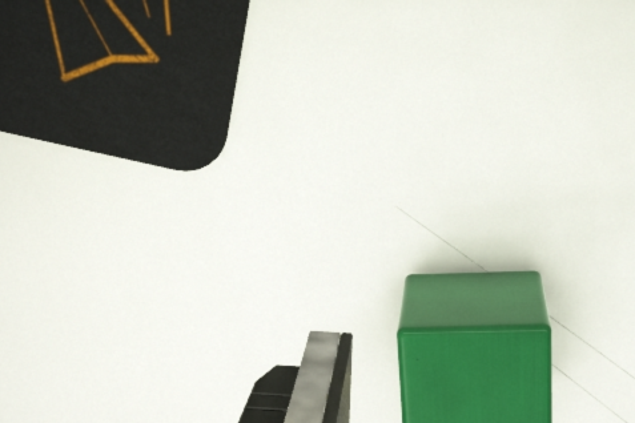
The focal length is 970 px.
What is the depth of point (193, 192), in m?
0.35
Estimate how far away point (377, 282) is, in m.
0.35
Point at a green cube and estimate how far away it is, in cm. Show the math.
Position in the image: (486, 325)
Opposite edges: (399, 368), (552, 364)
Apparent size = √((552 - 399)² + (368 - 364)²) = 153 px
Actual size ≈ 4.9 cm
Distance = focal length · actual size / apparent size = 970 · 4.9 / 153 = 31.1 cm
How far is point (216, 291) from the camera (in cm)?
35.9
